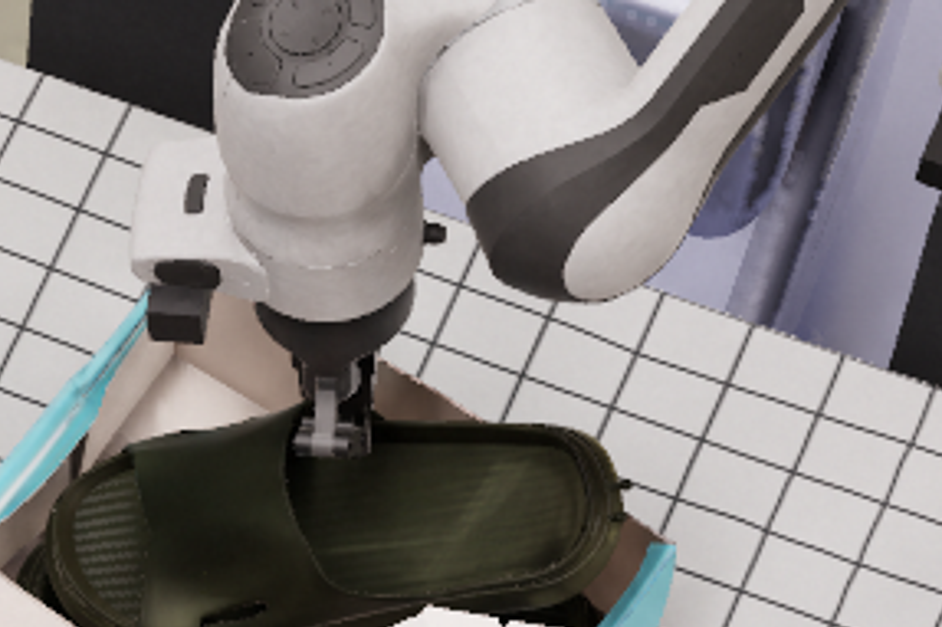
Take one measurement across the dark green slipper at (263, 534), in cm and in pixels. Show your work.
Real span ≈ 27.7 cm
Edge pixels: (49, 575), (613, 468)
Span in the image = √((613 - 49)² + (575 - 468)²) = 574 px
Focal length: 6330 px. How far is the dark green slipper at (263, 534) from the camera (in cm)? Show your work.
Distance from the camera = focal length × real span / span in the image = 6330 × 27.7 / 574 = 305.5 cm
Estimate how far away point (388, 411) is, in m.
3.088
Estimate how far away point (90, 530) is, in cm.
303.3
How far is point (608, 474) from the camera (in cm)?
296.0
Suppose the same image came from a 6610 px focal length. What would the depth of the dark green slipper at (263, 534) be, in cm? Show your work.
Distance from the camera = focal length × real span / span in the image = 6610 × 27.7 / 574 = 319.0 cm
